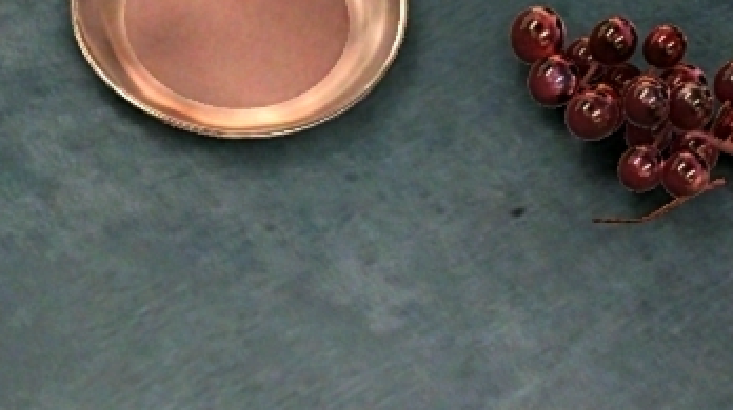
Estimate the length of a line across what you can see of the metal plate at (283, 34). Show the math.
True span ≈ 13.9 cm
Edge pixels: (70, 7), (408, 7)
Span in pixels = 408 − 70 = 338 px
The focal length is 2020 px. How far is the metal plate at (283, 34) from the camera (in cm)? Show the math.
Depth = focal length × true span ÷ span in pixels = 2020 × 13.9 ÷ 338 = 83.1 cm
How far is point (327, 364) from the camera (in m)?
0.766
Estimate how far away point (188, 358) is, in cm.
76.6
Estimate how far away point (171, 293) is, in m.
0.780
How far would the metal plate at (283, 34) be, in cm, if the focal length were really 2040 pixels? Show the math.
Depth = focal length × true span ÷ span in pixels = 2040 × 13.9 ÷ 338 = 83.9 cm
